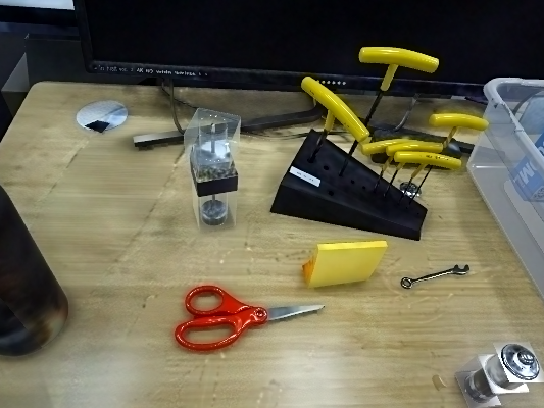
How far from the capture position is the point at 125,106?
0.667m

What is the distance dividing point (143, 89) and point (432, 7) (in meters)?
0.467

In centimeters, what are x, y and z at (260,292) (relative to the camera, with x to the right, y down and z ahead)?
(-1.3, 10.1, 47.2)

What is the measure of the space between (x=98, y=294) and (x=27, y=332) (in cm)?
8.6

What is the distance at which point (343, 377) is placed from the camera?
0.419 m

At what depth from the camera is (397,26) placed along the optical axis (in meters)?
0.582

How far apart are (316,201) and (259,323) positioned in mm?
175

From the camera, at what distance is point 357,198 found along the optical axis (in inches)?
21.39

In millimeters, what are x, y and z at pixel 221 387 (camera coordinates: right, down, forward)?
(-49, 179, 400)

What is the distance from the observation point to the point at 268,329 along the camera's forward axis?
44.3cm

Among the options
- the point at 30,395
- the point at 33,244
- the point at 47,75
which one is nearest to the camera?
the point at 33,244

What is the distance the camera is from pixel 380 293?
0.487 m

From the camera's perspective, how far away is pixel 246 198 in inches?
22.16

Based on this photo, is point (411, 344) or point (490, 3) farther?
point (490, 3)

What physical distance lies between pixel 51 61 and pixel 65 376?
96.2 centimetres

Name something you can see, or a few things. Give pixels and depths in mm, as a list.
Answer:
- dark grey water bottle (30, 304): 355 mm
- silvery disc (96, 119): 633 mm
- small clear container (500, 373): 363 mm
- red scissors (237, 311): 441 mm

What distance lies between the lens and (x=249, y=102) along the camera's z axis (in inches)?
27.83

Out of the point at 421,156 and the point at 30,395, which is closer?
the point at 30,395
